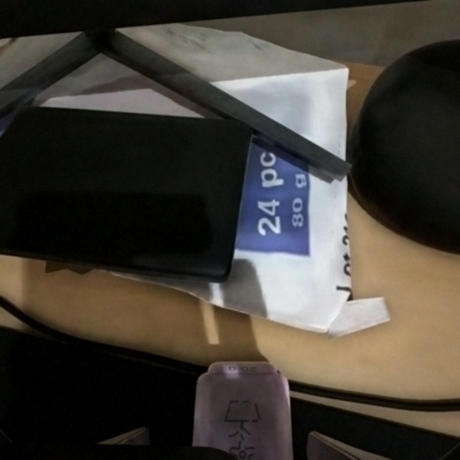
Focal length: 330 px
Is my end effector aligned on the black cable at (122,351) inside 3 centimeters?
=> no
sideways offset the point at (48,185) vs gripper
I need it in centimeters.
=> 10.7 centimeters to the left, more or less.
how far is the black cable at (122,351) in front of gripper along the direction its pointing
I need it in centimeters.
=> I'd say 5.4 centimeters.
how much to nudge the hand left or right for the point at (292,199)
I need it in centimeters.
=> From here, 4.2 centimeters to the right.
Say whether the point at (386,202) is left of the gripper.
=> no
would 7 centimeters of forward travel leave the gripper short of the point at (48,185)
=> yes
